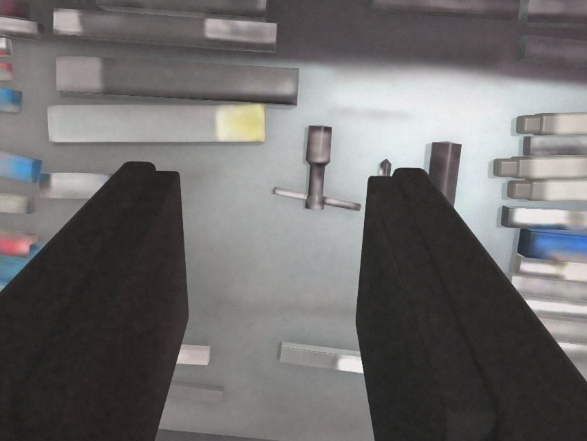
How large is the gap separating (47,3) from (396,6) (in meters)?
0.25

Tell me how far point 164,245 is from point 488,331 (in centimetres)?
3.6

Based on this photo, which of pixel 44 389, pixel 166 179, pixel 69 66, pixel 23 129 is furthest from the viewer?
pixel 23 129

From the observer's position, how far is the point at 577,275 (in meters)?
0.42

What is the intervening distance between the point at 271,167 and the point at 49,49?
18.6 centimetres

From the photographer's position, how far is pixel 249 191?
16.99 inches

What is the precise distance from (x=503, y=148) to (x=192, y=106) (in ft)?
0.75

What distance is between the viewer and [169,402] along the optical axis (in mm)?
457

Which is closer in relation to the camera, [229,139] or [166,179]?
[166,179]

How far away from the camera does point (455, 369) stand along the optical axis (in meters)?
0.04

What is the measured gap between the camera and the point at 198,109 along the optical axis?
1.314 feet

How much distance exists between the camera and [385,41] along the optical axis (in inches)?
16.34

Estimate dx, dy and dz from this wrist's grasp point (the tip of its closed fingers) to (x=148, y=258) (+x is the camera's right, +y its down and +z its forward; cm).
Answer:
(-1.1, 0.0, -2.0)

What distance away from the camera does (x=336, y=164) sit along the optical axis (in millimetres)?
428

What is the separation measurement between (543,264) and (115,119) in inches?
12.83

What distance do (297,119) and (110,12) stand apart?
151mm

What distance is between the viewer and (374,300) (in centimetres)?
6.4

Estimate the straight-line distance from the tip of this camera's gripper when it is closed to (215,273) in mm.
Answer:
372

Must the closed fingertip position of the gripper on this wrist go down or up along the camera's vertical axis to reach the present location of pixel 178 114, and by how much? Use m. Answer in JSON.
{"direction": "up", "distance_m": 0.079}

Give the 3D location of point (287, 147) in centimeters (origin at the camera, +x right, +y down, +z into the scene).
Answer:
(-0.5, -5.4, 42.7)

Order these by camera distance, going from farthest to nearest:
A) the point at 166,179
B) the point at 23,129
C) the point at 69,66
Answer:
the point at 23,129 > the point at 69,66 > the point at 166,179

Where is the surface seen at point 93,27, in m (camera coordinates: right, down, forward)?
(-0.141, -0.136, 0.398)

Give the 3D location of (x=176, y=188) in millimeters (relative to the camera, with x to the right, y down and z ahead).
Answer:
(-14, -4, 69)

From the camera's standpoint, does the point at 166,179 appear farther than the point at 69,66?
No

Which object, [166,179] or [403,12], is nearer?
[166,179]

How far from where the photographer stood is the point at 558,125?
1.332 feet

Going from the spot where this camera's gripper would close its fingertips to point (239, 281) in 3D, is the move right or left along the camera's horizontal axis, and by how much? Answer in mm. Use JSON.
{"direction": "left", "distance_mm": 39}
